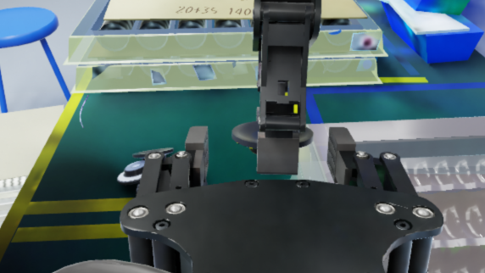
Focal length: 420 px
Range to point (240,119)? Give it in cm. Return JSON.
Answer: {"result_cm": 49.1}
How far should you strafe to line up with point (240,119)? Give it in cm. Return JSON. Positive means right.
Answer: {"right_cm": -1.8}
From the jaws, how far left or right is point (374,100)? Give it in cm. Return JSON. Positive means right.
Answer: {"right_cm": 15.2}
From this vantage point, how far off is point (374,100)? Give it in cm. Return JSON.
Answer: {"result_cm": 53.0}
